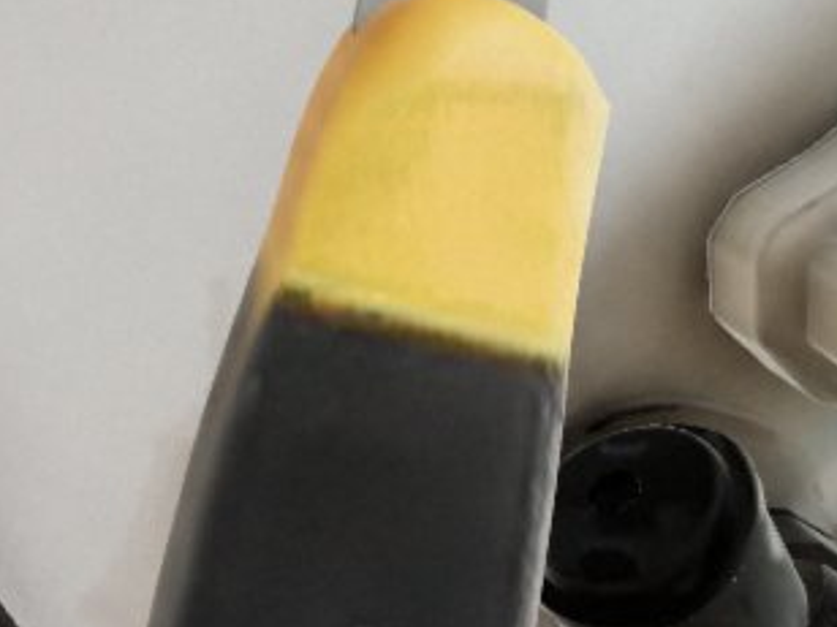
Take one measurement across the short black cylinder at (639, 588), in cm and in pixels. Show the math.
True size ≈ 3.1 cm
Edges: (557, 622), (777, 531)
Size in pixels = √((777 - 557)² + (622 - 531)²) = 238 px
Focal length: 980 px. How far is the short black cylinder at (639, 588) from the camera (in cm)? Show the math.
Distance = focal length · true size / size in pixels = 980 · 3.1 / 238 = 12.8 cm
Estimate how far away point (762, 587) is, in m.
0.125
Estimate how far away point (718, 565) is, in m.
0.120
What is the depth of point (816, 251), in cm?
12.1
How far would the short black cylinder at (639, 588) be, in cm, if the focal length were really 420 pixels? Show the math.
Distance = focal length · true size / size in pixels = 420 · 3.1 / 238 = 5.5 cm
